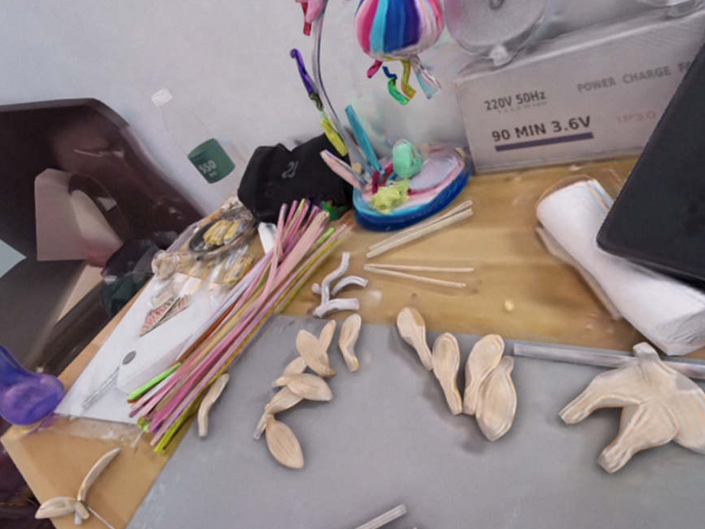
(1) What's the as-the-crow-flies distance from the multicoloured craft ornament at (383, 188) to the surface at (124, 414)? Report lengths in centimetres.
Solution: 42.6
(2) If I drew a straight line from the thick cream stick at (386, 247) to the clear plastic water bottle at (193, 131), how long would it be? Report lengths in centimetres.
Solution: 44.7
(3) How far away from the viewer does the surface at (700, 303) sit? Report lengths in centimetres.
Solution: 21.6
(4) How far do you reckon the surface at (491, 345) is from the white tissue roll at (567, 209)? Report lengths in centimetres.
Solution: 14.1
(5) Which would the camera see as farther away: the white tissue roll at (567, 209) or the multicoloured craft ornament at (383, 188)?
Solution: multicoloured craft ornament
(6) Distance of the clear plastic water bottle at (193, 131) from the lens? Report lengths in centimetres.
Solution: 65.5
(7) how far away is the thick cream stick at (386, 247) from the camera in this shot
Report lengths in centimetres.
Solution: 43.3
